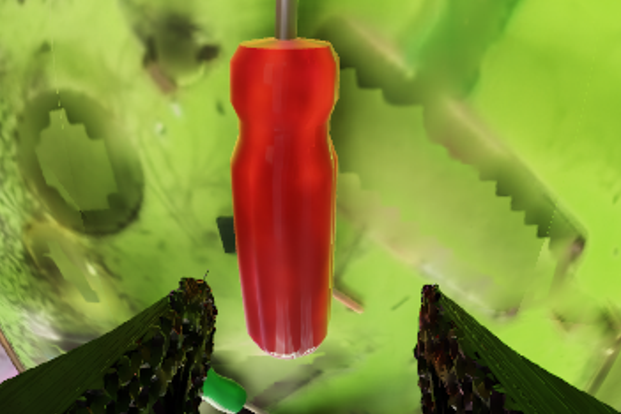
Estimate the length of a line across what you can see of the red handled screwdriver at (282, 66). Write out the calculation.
Actual span ≈ 2.8 cm
Edges: (230, 66), (339, 66)
Span in the image = 339 − 230 = 109 px
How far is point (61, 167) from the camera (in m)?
0.132
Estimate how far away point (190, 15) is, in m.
0.111
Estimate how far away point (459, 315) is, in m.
0.078
